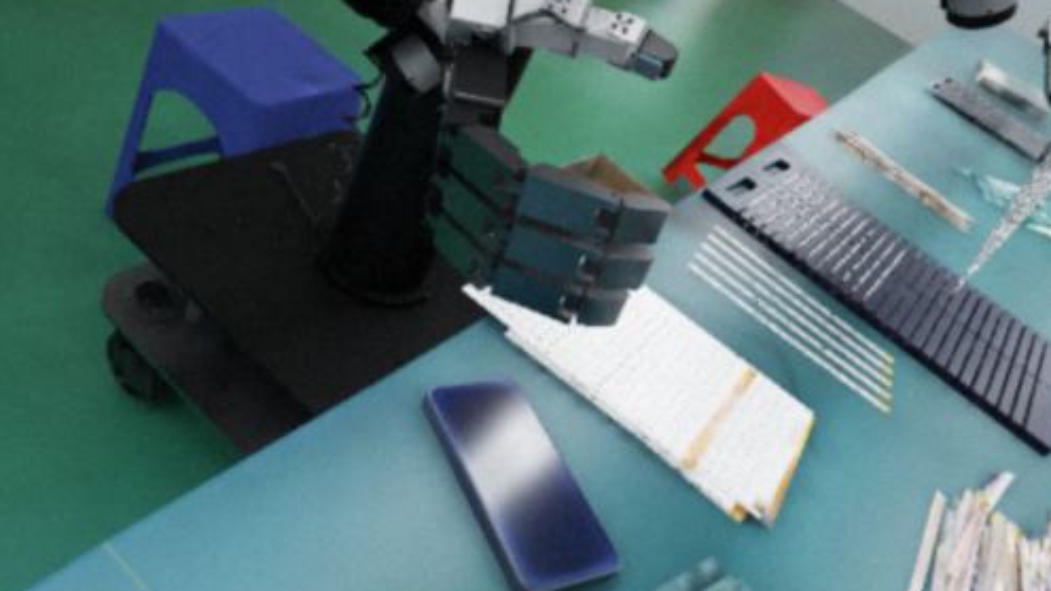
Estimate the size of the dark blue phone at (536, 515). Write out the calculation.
Physical span ≈ 15.9 cm
Edges: (470, 383), (574, 590)
Span in the image = √((574 − 470)² + (590 − 383)²) = 232 px
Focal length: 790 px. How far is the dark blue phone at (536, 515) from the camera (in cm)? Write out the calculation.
Depth = focal length × physical span ÷ span in the image = 790 × 15.9 ÷ 232 = 54.1 cm
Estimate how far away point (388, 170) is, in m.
1.013
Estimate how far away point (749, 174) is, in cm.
104.7
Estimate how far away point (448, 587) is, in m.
0.464
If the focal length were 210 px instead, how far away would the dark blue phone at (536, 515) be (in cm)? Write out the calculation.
Depth = focal length × physical span ÷ span in the image = 210 × 15.9 ÷ 232 = 14.4 cm
